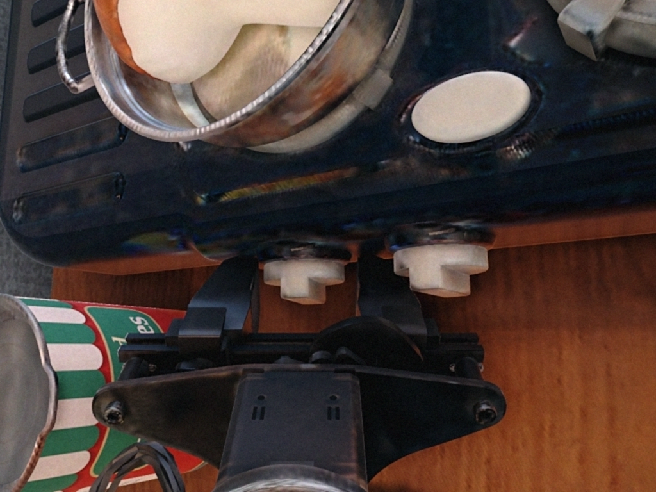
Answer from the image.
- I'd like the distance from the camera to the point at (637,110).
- 130 millimetres
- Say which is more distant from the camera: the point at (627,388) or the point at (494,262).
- the point at (494,262)
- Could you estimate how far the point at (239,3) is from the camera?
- 152 millimetres
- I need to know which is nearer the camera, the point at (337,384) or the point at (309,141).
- the point at (337,384)
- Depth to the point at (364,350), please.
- 152 millimetres
